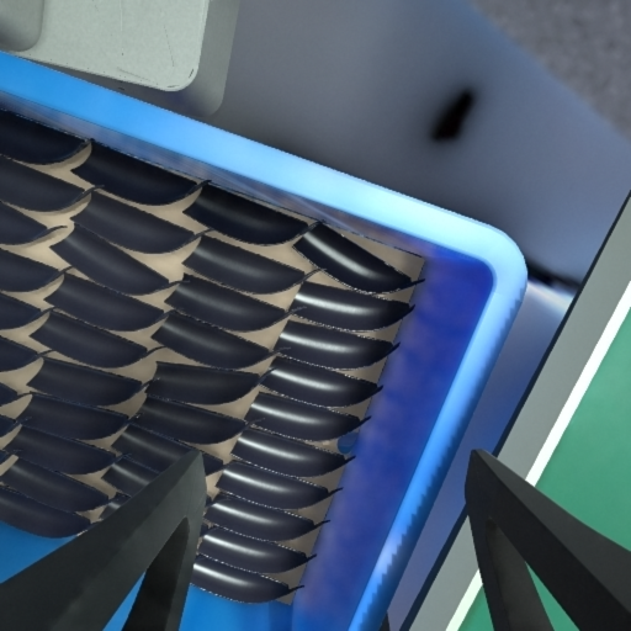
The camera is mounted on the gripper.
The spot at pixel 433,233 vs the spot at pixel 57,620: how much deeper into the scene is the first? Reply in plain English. The spot at pixel 433,233 is farther by 18.6 cm.
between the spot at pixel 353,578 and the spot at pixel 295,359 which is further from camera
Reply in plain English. The spot at pixel 295,359 is farther.
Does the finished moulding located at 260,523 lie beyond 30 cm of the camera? Yes
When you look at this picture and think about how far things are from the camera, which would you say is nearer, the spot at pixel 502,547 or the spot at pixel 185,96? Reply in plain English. The spot at pixel 502,547, I think.
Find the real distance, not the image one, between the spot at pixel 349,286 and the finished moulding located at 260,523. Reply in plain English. 24.4 cm
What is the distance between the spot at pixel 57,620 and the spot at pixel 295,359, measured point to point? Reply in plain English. Around 34.2 cm, point to point.
